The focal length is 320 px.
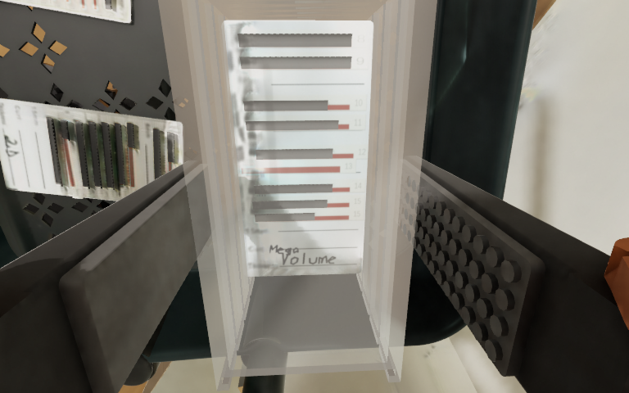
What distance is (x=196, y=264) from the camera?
0.211m

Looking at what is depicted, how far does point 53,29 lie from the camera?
15.9cm

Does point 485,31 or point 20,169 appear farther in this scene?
point 20,169

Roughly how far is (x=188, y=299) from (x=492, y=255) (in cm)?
17.9

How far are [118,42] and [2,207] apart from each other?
0.402 feet

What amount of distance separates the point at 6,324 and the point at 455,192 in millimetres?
72

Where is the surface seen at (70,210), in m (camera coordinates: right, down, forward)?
(-0.145, 0.008, 0.193)

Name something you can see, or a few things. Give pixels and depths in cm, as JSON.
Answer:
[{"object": "clear acrylic holder", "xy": [259, 124], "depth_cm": 7.4}]

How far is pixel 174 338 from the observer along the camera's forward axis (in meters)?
0.162

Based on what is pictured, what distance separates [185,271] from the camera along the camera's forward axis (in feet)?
0.249

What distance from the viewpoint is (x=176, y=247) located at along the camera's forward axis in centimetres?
7.1

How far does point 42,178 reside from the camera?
0.604 feet

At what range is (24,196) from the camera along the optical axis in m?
0.189

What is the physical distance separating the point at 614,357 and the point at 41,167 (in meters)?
0.238

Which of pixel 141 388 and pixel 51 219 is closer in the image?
pixel 51 219

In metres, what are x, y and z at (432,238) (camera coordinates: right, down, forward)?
(0.027, 0.010, 0.075)

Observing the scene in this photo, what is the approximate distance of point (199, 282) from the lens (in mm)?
203

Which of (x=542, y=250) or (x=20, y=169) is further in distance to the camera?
(x=20, y=169)
